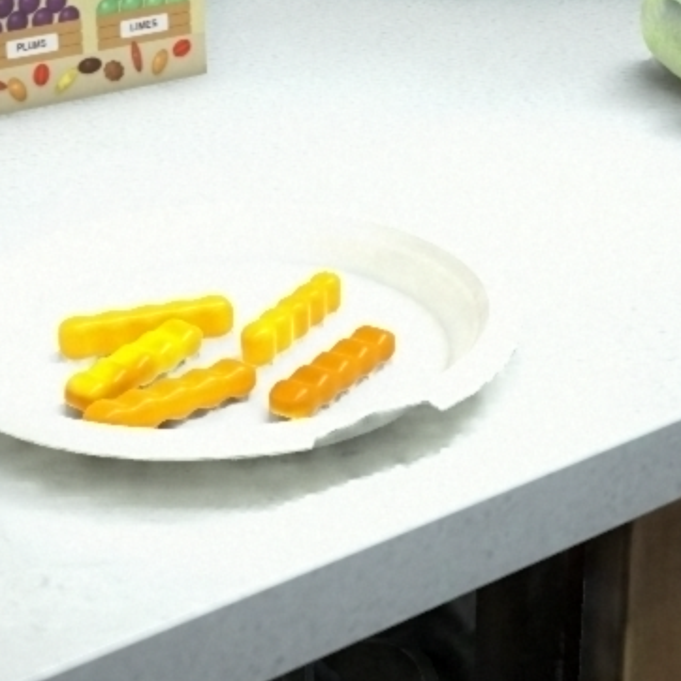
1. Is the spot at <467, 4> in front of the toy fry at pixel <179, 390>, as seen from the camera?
no
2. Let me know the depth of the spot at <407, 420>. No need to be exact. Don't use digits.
twenty inches
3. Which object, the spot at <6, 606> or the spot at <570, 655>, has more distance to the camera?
the spot at <570, 655>
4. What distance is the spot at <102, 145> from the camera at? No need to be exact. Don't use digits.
twenty-eight inches
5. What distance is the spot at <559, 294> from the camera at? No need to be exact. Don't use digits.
twenty-three inches
